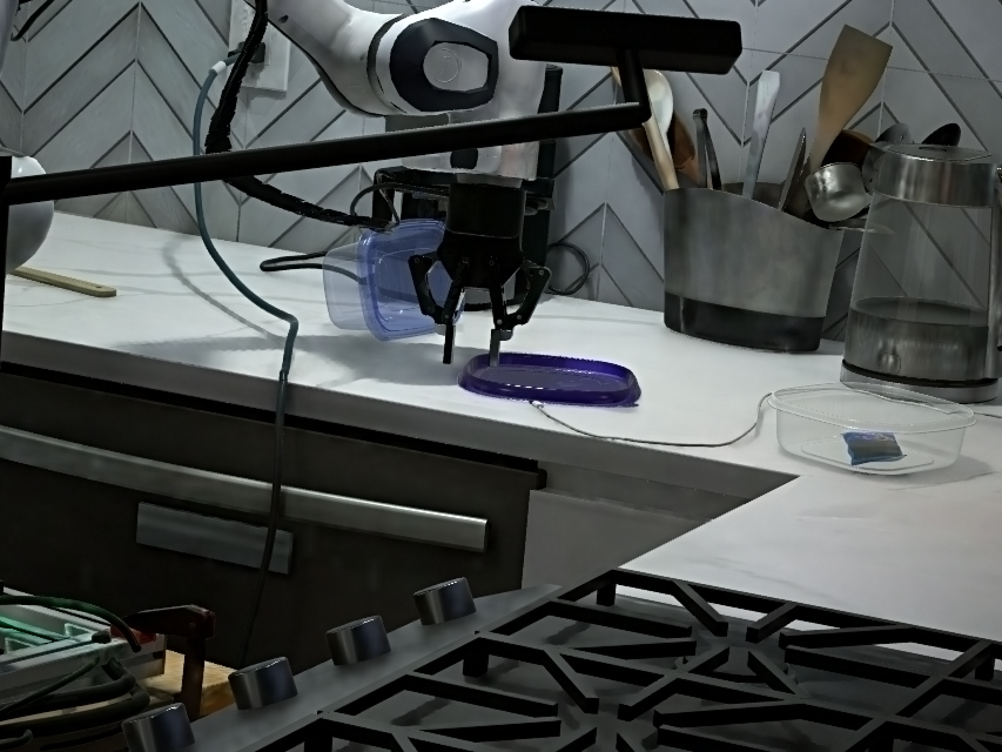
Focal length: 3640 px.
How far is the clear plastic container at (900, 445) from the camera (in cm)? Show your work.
Actual size ≈ 16.8 cm
Opposite edges: (776, 415), (963, 441)
Size in the image = √((963 − 776)² + (441 − 415)²) = 189 px
Distance = focal length × actual size / size in the image = 3640 × 16.8 / 189 = 323.6 cm
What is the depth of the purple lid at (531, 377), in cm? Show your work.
Actual size ≈ 17.1 cm
Opposite edges: (460, 372), (640, 387)
Size in the image = √((640 − 460)² + (387 − 372)²) = 181 px
Distance = focal length × actual size / size in the image = 3640 × 17.1 / 181 = 343.9 cm
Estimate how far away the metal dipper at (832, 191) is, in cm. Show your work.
Actual size ≈ 5.8 cm
Opposite edges: (807, 193), (864, 190)
Size in the image = √((864 − 807)² + (193 − 190)²) = 57 px
Distance = focal length × actual size / size in the image = 3640 × 5.8 / 57 = 370.4 cm
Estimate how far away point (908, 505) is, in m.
3.103
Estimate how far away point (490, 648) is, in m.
2.464
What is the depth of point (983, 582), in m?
2.862
